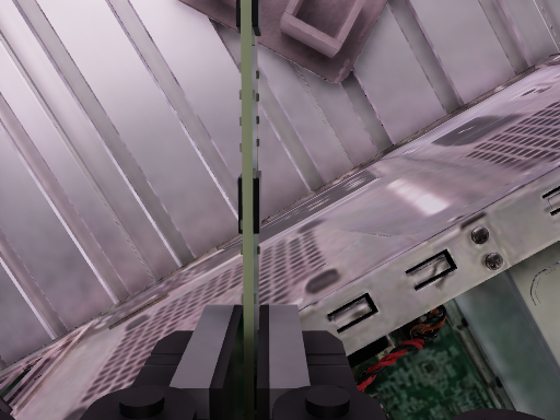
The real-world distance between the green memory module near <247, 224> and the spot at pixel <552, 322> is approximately 11.0 cm.
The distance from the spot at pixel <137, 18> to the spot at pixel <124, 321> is 15.3 cm.
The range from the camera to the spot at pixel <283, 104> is 31.5 cm.
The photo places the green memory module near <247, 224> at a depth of 9.5 cm.
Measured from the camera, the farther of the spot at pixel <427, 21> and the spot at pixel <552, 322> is the spot at pixel <427, 21>.
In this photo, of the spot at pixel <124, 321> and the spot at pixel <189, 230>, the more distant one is the spot at pixel <189, 230>.
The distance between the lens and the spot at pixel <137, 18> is 31.5 cm.
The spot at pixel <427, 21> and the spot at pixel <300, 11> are 6.4 cm apart.
